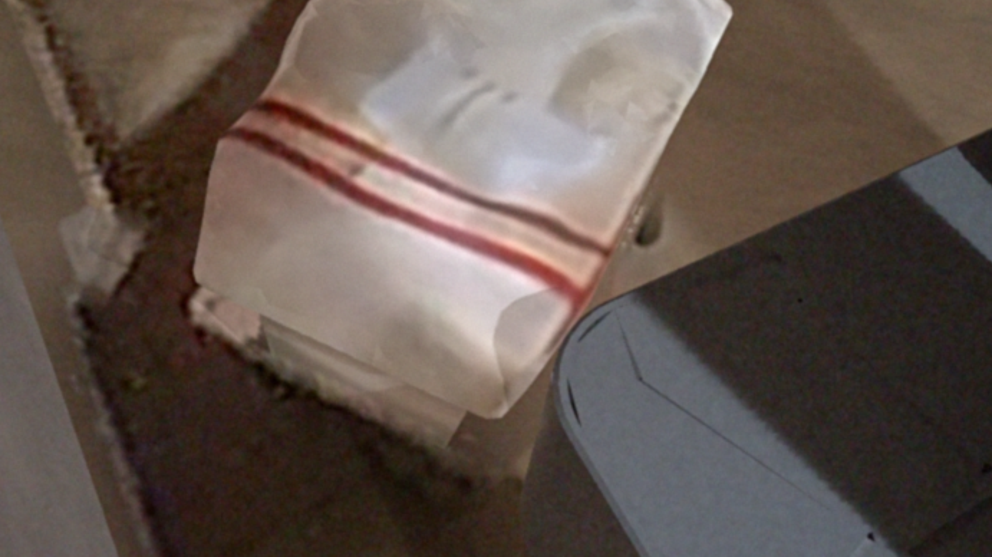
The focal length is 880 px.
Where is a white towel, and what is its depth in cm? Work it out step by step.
Pixel: (490, 206)
Edge pixels: (282, 51), (628, 224)
Span in pixels = √((628 − 282)² + (224 − 51)²) = 387 px
True span ≈ 21.7 cm
Distance from the camera = focal length × true span ÷ span in pixels = 880 × 21.7 ÷ 387 = 49.3 cm
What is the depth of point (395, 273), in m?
0.441
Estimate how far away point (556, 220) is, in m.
0.465
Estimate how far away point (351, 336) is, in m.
0.416
